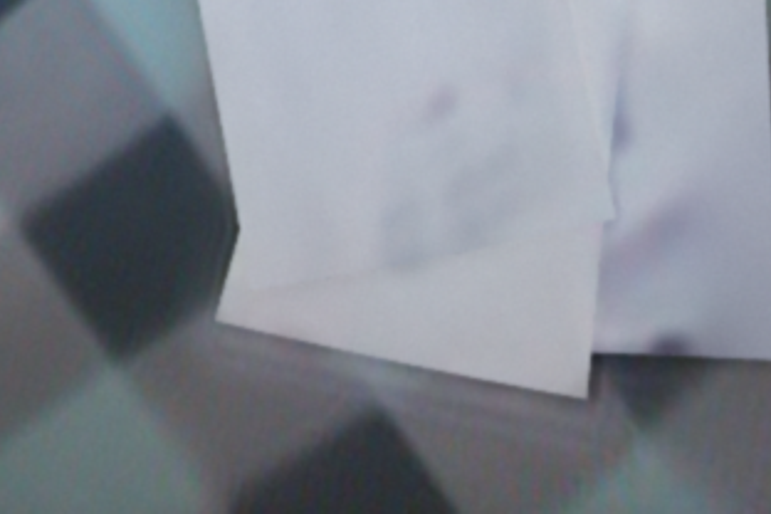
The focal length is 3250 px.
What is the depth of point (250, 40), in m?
1.842
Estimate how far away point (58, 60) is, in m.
1.845
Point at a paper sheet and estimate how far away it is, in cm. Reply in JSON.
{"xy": [485, 317], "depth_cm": 180.1}
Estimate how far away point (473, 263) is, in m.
1.808
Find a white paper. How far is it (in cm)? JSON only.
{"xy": [683, 134], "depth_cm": 179.7}
